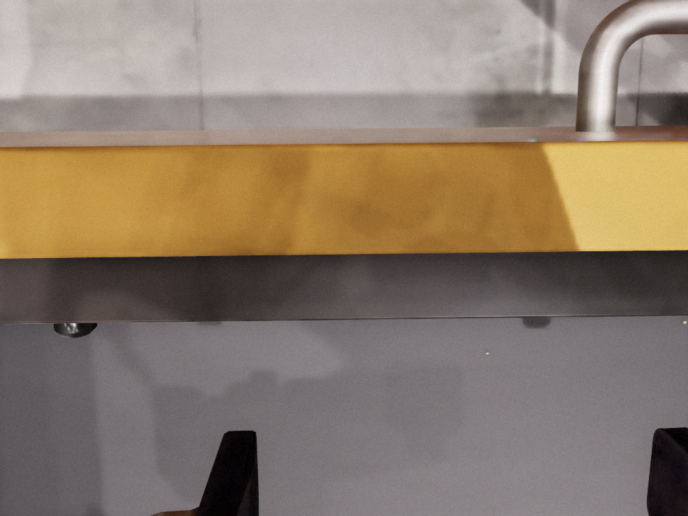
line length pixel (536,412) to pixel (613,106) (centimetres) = 9.2
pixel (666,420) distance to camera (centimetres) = 20.9
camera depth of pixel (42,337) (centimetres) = 20.0
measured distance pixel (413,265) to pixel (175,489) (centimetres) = 11.4
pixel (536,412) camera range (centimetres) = 20.7
